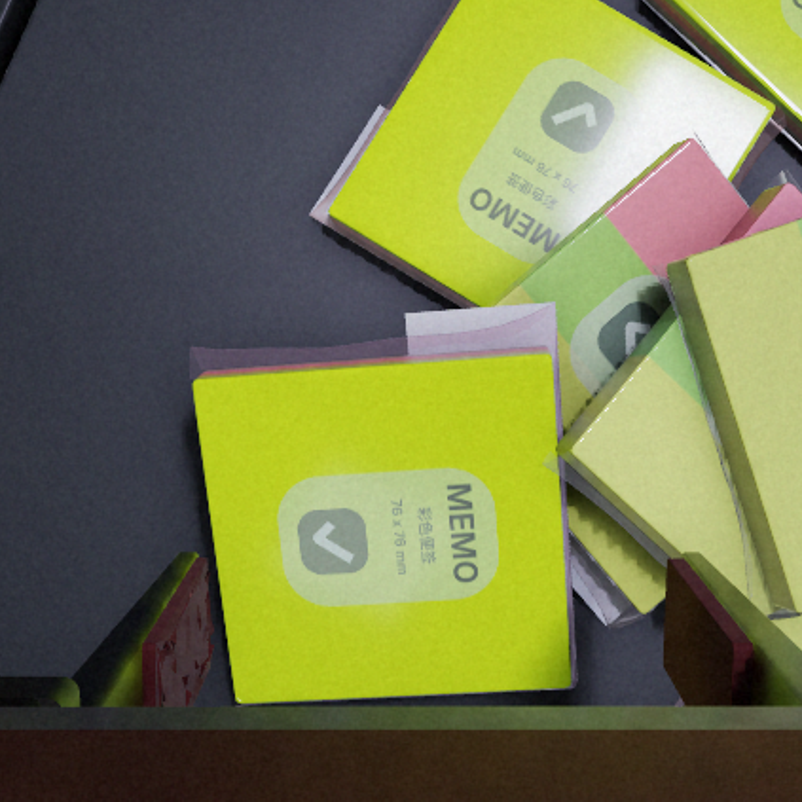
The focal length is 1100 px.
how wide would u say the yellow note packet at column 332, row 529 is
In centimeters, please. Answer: around 7.8 centimeters
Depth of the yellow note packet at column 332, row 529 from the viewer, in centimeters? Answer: around 24.2 centimeters
